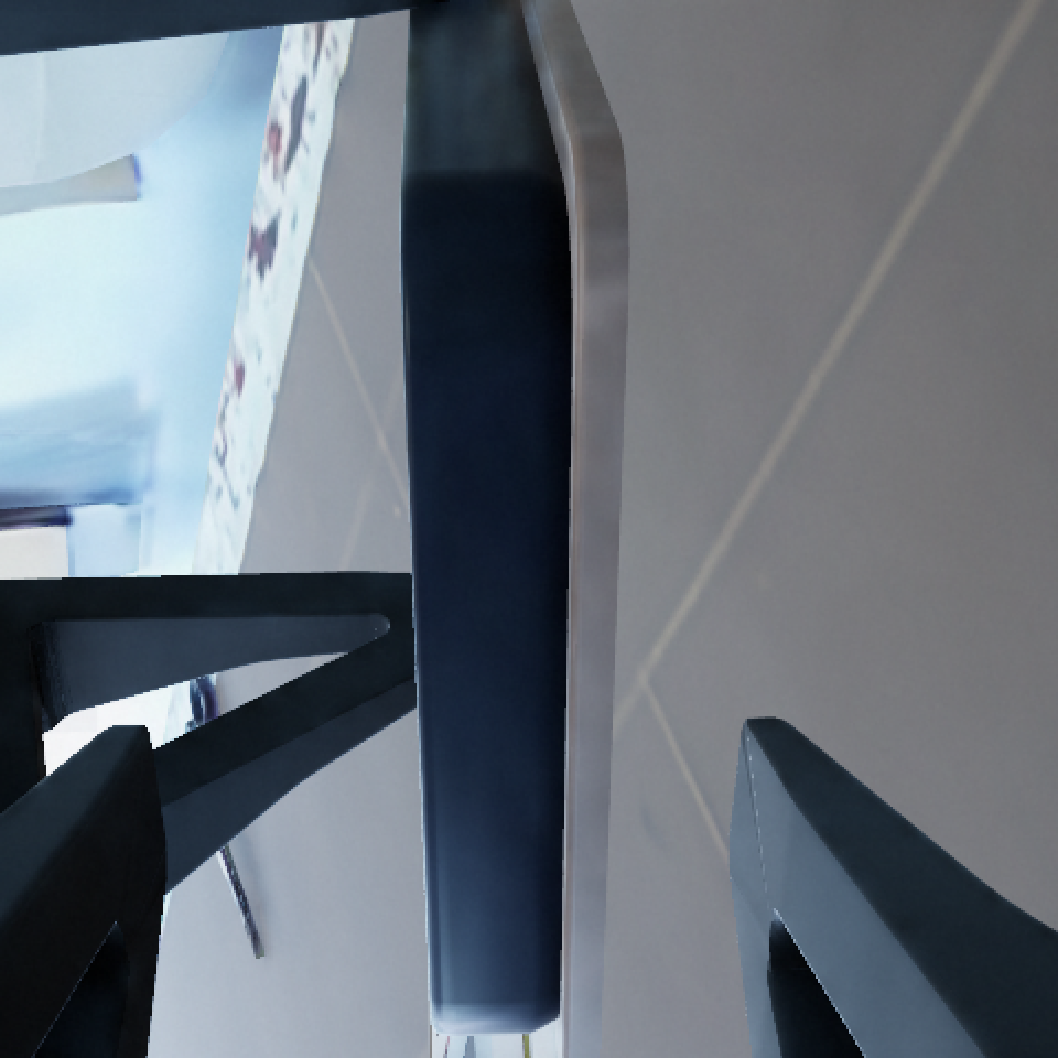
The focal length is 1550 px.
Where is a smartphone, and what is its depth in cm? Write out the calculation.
Pixel: (519, 139)
Endpoints: (410, 529), (618, 529)
Size in the image = 618 − 410 = 208 px
Physical size ≈ 1.4 cm
Distance = focal length × physical size ÷ size in the image = 1550 × 1.4 ÷ 208 = 10.4 cm
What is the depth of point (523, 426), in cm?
10.4
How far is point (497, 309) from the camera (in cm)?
10.0
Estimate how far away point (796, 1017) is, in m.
0.10
